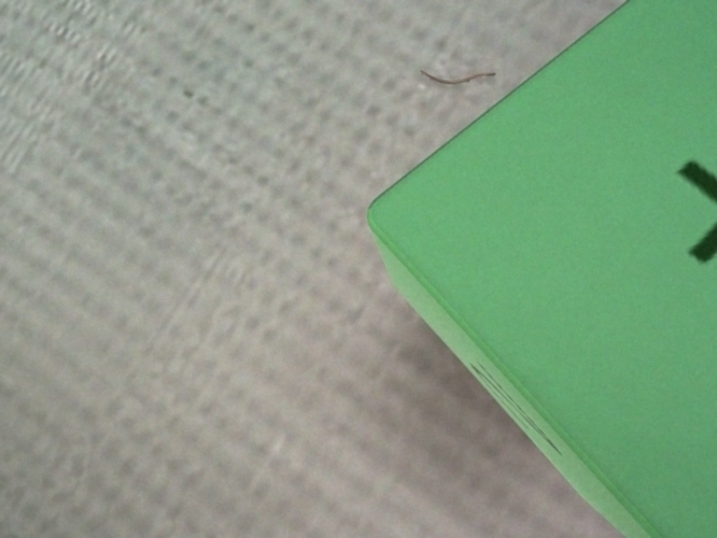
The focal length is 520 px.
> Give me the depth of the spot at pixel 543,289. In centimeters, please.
6.2 cm
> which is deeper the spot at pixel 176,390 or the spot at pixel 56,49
the spot at pixel 56,49
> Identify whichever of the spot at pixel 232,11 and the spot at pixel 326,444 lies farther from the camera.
the spot at pixel 232,11
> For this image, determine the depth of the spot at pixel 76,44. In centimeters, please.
21.3 cm
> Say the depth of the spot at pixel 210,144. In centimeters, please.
19.9 cm
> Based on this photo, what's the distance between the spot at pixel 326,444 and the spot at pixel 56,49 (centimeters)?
19.2 cm
